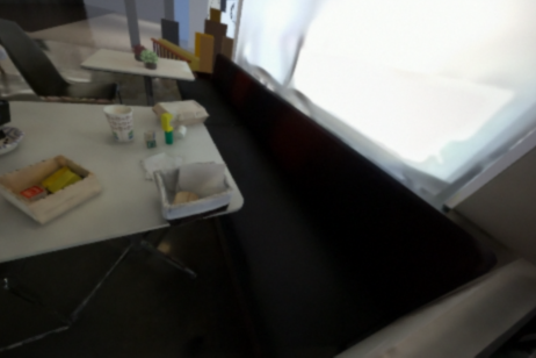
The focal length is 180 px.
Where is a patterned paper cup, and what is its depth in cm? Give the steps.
Location: (113, 112)
Edge pixels: (117, 104), (117, 140)
Size in the image = 140 - 104 = 36 px
Physical size: about 13.2 cm
Depth = focal length * physical size / size in the image = 180 * 13.2 / 36 = 66.0 cm
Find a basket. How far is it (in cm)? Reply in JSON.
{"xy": [195, 209], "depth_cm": 45.1}
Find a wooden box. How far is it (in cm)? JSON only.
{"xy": [52, 206], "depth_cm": 41.3}
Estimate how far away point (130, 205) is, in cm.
49.5
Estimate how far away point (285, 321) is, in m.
0.59
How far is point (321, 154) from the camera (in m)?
0.95
